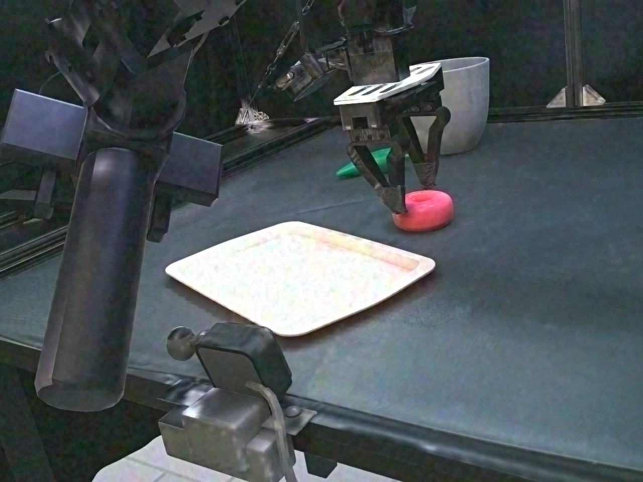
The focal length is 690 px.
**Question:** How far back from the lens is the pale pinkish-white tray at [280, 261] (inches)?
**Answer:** 25.0 inches

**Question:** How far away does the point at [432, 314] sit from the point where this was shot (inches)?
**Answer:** 19.4 inches

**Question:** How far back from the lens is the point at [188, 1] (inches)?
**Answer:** 7.3 inches

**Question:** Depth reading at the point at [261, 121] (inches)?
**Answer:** 50.9 inches

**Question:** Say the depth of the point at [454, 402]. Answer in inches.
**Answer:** 15.3 inches

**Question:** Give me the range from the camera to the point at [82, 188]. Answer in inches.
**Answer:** 10.3 inches

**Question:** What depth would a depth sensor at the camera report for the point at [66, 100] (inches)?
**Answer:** 42.7 inches

